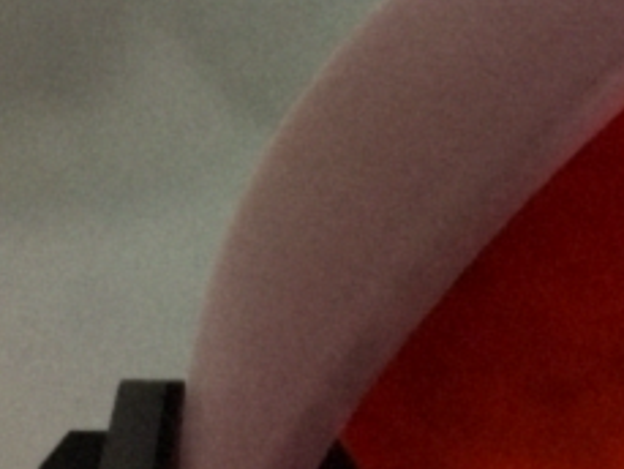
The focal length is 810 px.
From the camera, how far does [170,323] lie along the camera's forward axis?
0.762ft

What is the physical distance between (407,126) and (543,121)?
13mm

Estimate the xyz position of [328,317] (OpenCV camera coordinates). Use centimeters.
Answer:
(0.1, 0.5, 5.1)

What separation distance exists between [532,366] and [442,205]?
0.045m

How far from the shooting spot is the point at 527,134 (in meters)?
0.044

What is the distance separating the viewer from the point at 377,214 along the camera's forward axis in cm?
5.2

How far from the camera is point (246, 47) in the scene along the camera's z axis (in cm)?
19.9

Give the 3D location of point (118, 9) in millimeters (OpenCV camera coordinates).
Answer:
(-45, -53, 184)

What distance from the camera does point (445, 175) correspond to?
48 mm

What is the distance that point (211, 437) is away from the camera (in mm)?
63

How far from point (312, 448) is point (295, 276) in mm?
13

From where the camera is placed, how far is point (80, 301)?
219mm

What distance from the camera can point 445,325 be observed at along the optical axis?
91 mm

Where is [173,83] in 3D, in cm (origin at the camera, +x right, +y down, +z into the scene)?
(-3.5, -3.8, 19.7)

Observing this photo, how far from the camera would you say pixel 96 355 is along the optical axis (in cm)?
22.9
